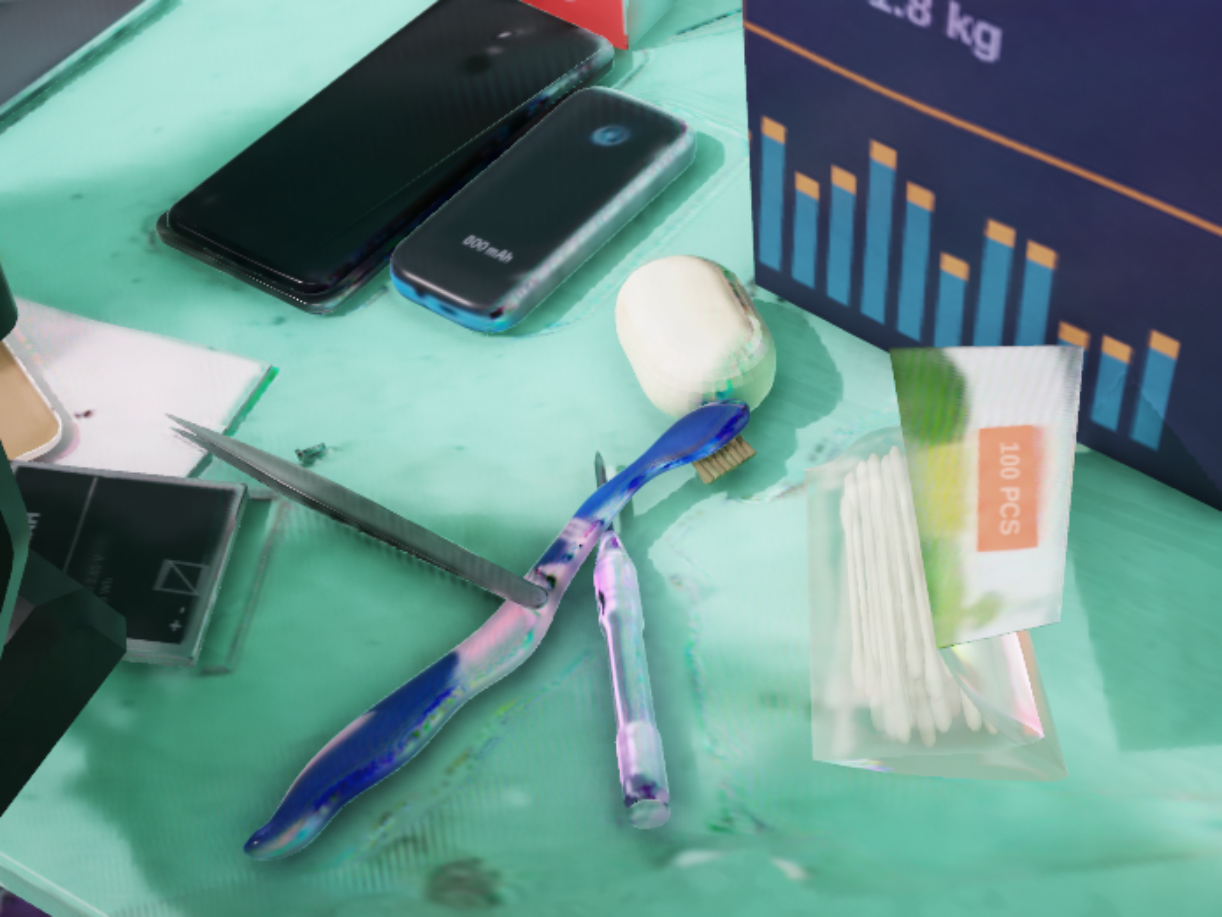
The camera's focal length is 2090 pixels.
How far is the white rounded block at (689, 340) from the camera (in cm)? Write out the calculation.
Physical size ~ 4.1 cm
Endpoints: (633, 369), (756, 308)
Apparent size = sqrt((756 - 633)**2 + (369 - 308)**2) = 137 px
Distance = focal length * physical size / apparent size = 2090 * 4.1 / 137 = 62.5 cm
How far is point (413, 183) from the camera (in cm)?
68.8
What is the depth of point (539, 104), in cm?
71.6
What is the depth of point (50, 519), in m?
0.592
